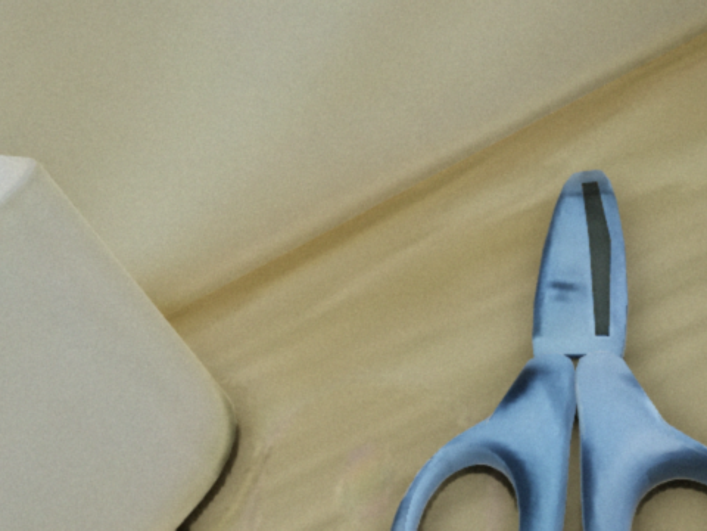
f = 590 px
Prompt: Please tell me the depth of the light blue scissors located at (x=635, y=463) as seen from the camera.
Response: 102 mm

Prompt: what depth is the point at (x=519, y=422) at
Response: 117 mm

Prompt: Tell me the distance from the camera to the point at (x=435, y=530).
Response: 115 mm

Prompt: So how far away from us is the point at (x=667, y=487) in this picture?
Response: 106 mm

